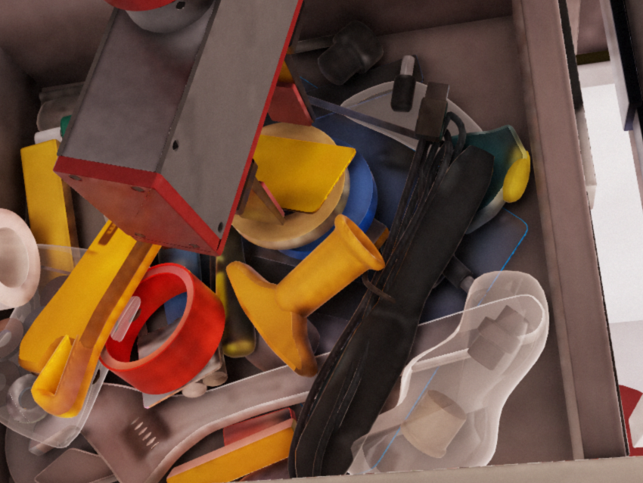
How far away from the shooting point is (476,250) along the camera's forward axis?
51.2cm

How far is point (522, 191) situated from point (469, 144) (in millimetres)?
40

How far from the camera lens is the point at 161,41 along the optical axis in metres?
0.340

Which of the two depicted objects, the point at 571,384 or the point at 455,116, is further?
the point at 455,116

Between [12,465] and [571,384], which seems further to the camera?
[12,465]

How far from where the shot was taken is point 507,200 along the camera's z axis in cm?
49.1

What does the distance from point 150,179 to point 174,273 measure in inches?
7.33

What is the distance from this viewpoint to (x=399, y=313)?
0.468 m

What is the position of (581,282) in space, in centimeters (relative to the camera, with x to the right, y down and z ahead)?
(11.3, 1.8, 39.1)

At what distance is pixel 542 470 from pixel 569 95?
17.6 centimetres

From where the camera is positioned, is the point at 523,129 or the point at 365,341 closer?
the point at 365,341

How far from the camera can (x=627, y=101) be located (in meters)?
0.471

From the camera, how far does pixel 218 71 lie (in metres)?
0.349

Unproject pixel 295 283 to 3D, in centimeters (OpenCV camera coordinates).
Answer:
(-1.4, 2.2, 47.2)

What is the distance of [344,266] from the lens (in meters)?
0.465

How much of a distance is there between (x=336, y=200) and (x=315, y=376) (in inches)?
3.78

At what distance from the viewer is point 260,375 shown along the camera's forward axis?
49.6cm
